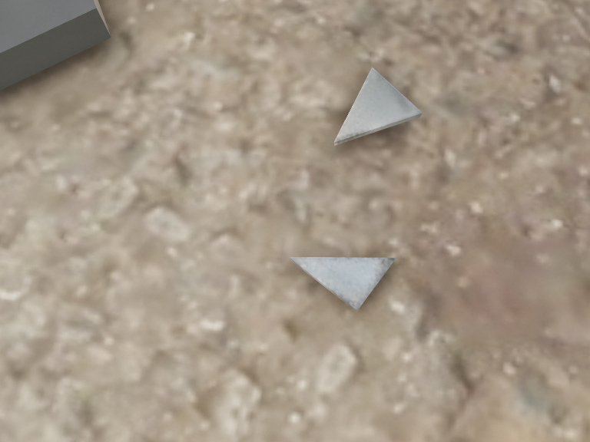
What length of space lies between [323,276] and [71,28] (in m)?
0.091

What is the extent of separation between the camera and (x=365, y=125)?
0.158 meters

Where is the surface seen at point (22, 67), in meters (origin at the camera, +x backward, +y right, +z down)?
(-0.161, -0.073, -0.041)

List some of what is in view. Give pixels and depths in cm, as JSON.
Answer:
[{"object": "steel triangle offcut", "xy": [358, 275], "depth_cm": 15.1}]

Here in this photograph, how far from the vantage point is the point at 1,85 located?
0.163 m

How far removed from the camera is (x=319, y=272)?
0.496 ft

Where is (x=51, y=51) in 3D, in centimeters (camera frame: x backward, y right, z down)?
(-16.0, -6.5, -4.5)

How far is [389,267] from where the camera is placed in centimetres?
15.1

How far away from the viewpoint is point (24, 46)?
15.3 centimetres

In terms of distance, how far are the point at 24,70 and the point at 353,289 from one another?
10.6 cm

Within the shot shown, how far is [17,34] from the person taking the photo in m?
0.152

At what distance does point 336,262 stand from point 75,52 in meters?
0.092

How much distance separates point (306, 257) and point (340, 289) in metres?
0.012

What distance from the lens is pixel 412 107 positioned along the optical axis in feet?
0.521

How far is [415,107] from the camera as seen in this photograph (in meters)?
0.159
